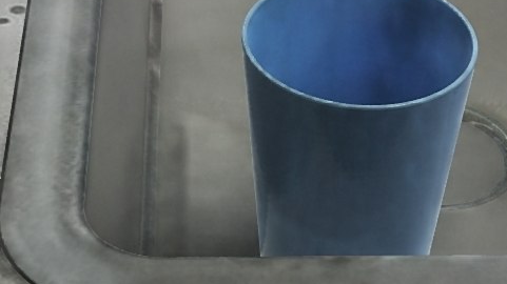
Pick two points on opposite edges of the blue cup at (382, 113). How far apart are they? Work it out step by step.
Actual size ≈ 4.4 cm
Opposite edges: (247, 115), (462, 113)
Size in pixels = √((462 − 247)² + (115 − 113)²) = 215 px
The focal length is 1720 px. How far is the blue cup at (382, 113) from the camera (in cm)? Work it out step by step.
Distance = focal length × actual size / size in pixels = 1720 × 4.4 / 215 = 35.2 cm
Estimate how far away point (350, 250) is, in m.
0.36
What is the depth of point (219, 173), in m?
0.42
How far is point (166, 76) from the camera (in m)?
0.45
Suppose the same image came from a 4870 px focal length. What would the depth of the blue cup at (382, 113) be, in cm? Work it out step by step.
Distance = focal length × actual size / size in pixels = 4870 × 4.4 / 215 = 99.7 cm
